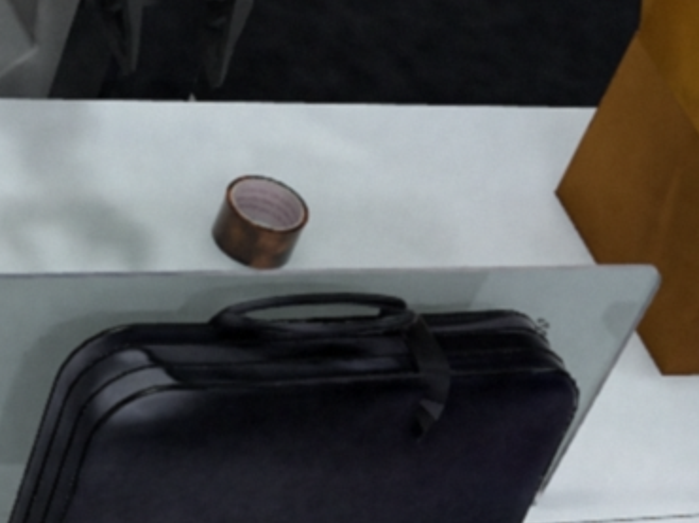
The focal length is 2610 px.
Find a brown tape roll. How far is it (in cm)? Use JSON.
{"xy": [259, 246], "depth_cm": 254.7}
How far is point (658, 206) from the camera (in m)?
2.632
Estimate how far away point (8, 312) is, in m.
2.006
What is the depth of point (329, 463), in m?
2.047
